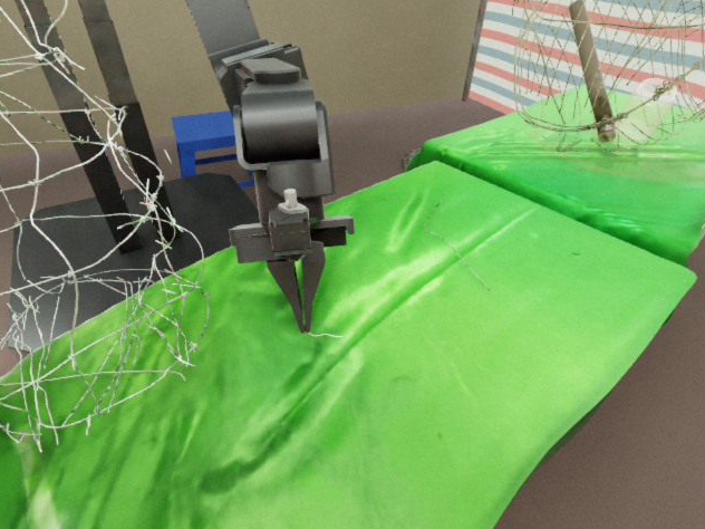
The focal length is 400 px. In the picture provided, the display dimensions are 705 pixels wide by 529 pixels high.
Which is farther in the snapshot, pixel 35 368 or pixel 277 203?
pixel 35 368

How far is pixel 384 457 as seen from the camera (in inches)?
12.43

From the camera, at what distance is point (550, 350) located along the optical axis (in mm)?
390

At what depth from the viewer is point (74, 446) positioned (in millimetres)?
343

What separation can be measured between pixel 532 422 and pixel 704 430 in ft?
3.063

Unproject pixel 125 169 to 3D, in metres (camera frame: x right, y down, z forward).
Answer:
(-1.057, -0.444, 1.875)

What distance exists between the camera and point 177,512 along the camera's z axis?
299mm

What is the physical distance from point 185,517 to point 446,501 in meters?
0.192

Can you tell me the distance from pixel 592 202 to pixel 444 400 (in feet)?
1.423

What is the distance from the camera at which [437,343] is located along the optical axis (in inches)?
15.63

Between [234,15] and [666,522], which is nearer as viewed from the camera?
[234,15]

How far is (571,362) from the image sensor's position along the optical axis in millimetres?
380

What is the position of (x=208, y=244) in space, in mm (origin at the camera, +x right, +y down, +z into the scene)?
(-375, -51, 1046)

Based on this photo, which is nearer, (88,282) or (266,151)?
(266,151)

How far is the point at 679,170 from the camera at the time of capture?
69.6 cm

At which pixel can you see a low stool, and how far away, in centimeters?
(200, 133), 145.6 centimeters

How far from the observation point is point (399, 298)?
0.444 metres

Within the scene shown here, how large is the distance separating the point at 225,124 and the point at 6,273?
880 mm
